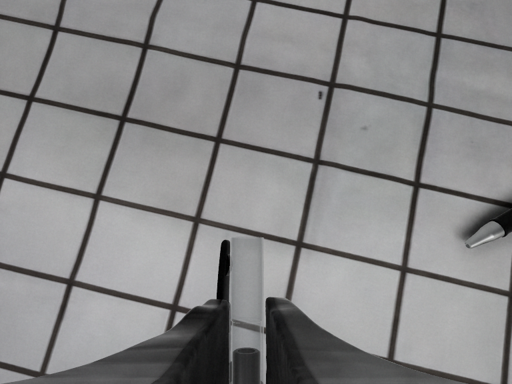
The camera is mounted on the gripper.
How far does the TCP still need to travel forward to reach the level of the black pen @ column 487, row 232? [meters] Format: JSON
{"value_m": 0.046}

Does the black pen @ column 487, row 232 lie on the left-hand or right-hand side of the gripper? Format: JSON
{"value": "right"}

